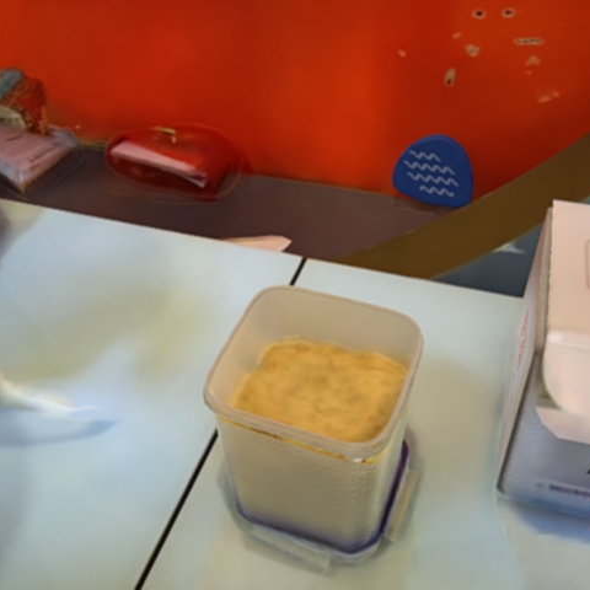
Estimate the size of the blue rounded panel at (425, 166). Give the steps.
Physical size ≈ 15.6 cm
Edge pixels: (398, 159), (473, 178)
Apparent size = √((473 − 398)² + (178 − 159)²) = 77 px
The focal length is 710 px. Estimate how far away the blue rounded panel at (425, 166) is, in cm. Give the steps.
Distance from the camera = focal length × physical size / apparent size = 710 × 15.6 / 77 = 143.8 cm
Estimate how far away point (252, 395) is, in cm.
43.7
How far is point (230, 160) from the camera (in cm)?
161.3
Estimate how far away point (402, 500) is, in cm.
46.9
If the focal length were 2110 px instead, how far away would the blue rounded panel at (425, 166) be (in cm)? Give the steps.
Distance from the camera = focal length × physical size / apparent size = 2110 × 15.6 / 77 = 427.5 cm
